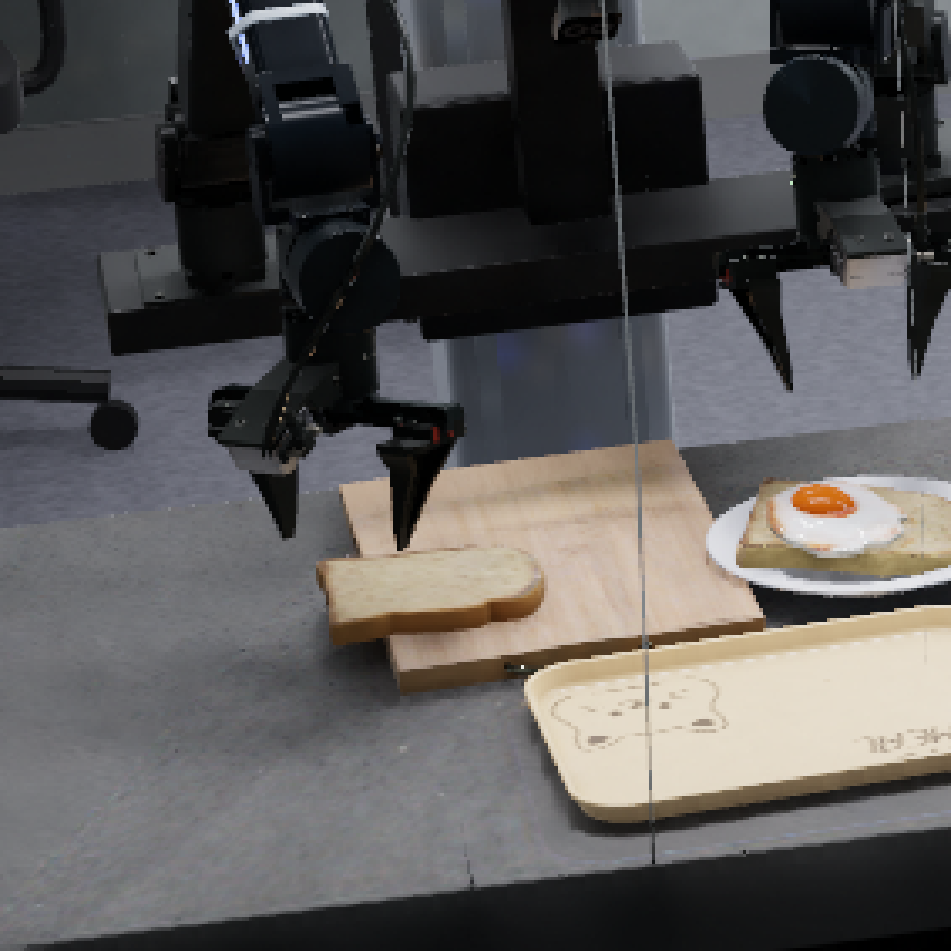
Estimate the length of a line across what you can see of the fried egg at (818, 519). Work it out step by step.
Physical size ≈ 9.1 cm
Opposite edges: (766, 519), (906, 519)
Size in pixels = 906 - 766 = 140 px
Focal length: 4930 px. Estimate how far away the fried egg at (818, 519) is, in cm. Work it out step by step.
Depth = focal length · physical size / size in pixels = 4930 · 9.1 / 140 = 320.4 cm
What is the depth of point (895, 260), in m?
3.17
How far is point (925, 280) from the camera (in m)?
3.25
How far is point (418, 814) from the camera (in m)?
2.90
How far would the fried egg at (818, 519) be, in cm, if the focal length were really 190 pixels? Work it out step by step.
Depth = focal length · physical size / size in pixels = 190 · 9.1 / 140 = 12.3 cm
